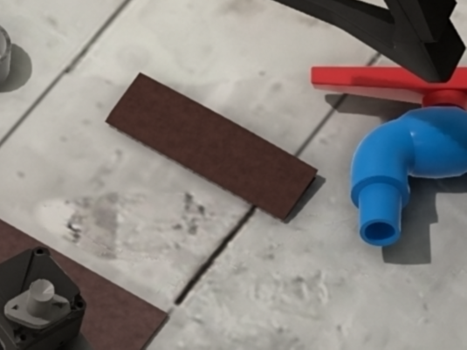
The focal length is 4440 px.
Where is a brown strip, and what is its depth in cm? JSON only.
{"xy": [253, 166], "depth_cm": 160.6}
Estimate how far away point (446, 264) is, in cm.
158.8
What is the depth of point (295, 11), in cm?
165.6
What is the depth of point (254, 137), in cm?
161.2
